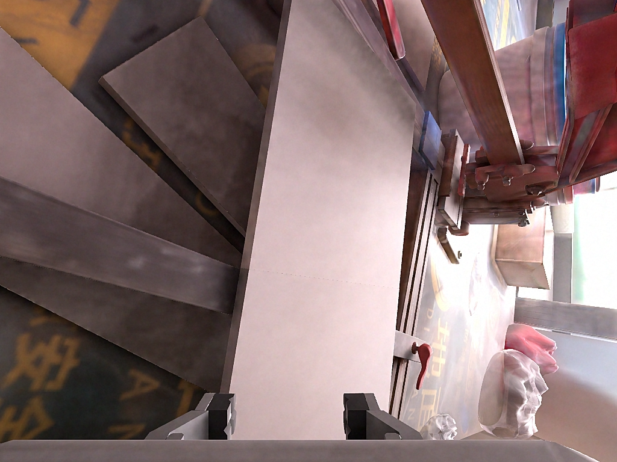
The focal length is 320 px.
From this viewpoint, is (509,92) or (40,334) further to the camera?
(509,92)

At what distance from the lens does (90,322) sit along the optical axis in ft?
0.64

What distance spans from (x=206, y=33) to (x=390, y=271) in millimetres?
285

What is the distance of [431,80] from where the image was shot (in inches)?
24.40

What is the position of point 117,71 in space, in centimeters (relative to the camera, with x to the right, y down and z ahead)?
(-12.3, -10.3, 20.4)

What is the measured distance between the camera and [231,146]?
0.861 ft

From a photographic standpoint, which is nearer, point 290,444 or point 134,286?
point 290,444

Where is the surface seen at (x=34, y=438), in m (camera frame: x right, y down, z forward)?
(-0.158, 0.119, 0.183)

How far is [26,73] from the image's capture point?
17.2cm

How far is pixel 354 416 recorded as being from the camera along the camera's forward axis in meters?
0.14

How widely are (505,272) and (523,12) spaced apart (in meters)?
1.18

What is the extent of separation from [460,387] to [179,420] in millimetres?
804

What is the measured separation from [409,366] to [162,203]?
407 mm

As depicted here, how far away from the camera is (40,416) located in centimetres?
18.3

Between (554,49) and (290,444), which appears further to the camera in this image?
(554,49)

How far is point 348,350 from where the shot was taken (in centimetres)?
29.7

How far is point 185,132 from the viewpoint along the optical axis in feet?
0.77
